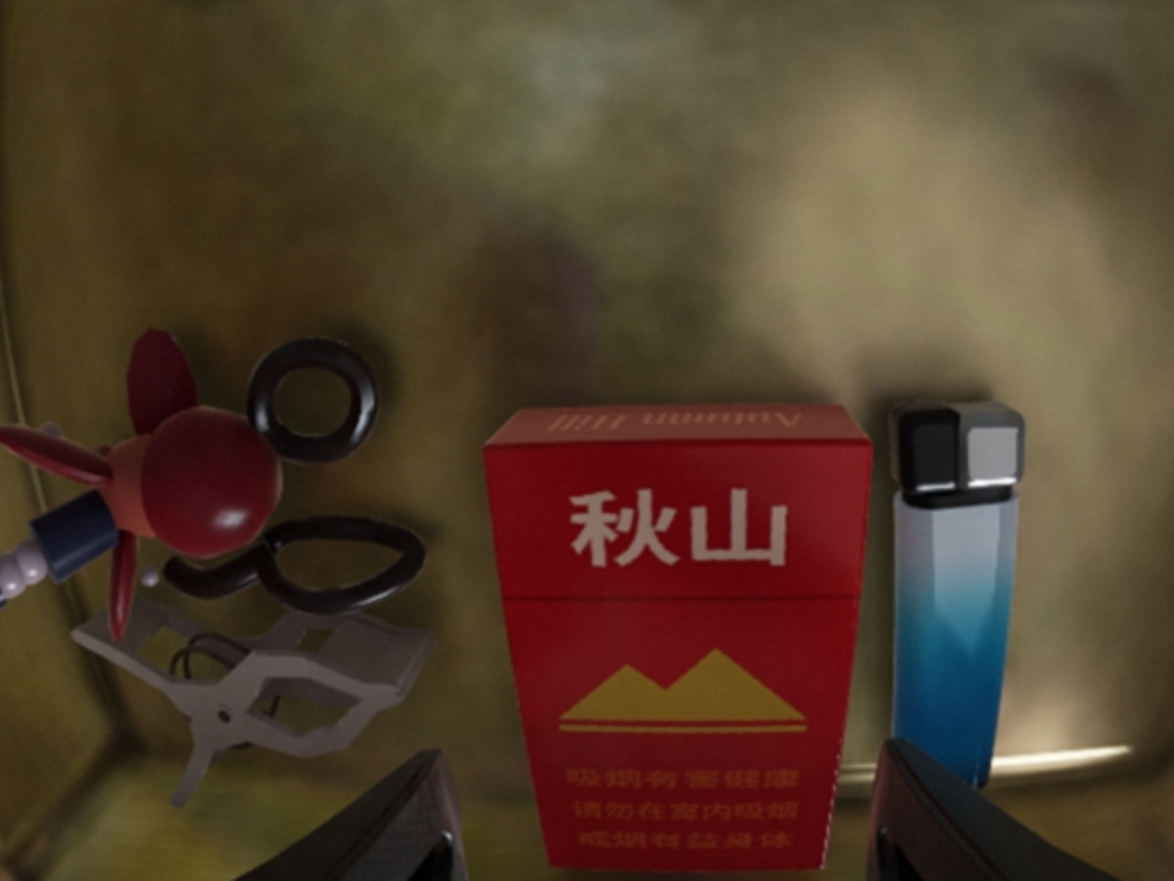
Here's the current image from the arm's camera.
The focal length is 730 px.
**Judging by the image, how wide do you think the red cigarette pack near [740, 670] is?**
~5.4 centimeters.

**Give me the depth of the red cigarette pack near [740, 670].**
~11.3 centimeters.

